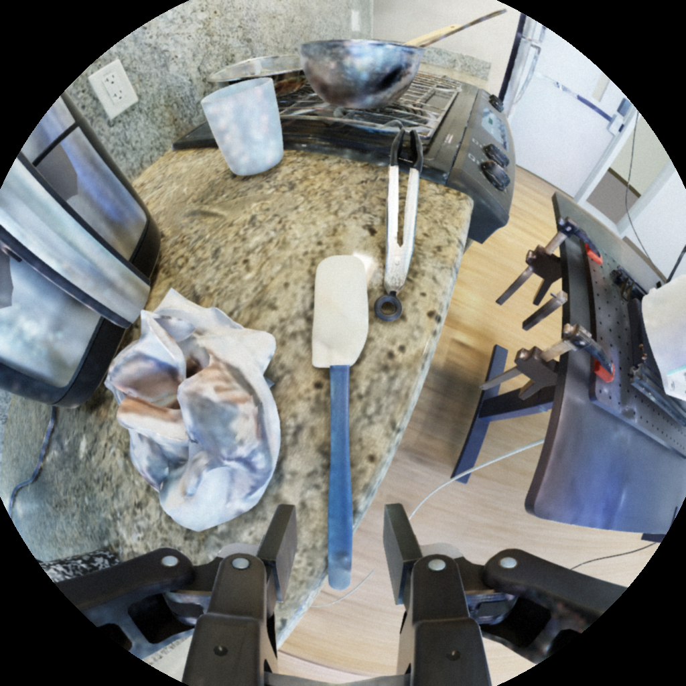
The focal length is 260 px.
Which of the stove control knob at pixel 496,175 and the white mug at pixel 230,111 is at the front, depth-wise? The white mug.
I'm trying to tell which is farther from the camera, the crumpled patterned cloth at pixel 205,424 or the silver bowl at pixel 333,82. The silver bowl.
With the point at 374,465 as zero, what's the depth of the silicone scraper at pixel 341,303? 1.3 inches.
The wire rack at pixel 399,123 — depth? 10.2 inches.
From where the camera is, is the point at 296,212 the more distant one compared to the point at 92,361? Yes.
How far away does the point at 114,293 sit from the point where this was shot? 4.8 inches.
